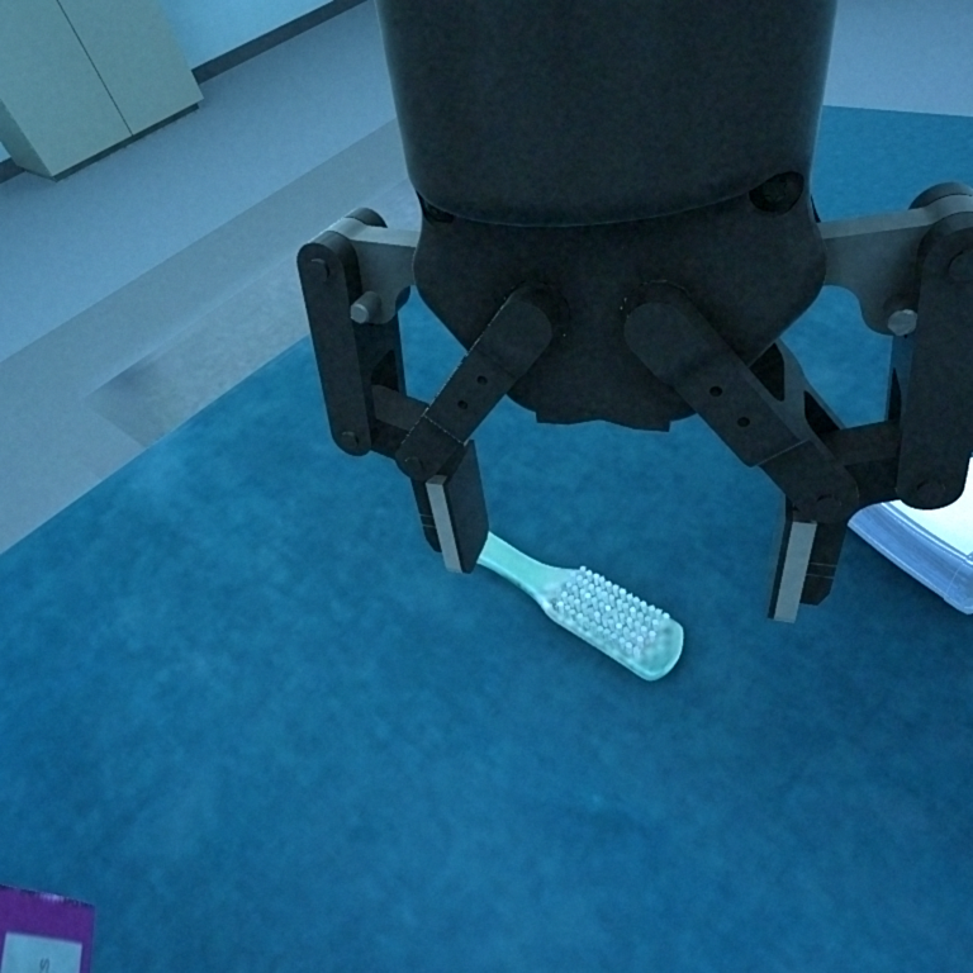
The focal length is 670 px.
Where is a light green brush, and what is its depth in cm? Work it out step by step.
Location: (612, 611)
Edge pixels: (563, 627), (597, 574)
Size in the image = sqrt((597 - 563)**2 + (627 - 574)**2) = 63 px
Physical size ~ 3.2 cm
Depth = focal length * physical size / size in the image = 670 * 3.2 / 63 = 34.0 cm
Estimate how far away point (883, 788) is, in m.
0.268
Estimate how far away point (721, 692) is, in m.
0.305
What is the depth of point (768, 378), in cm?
15.3
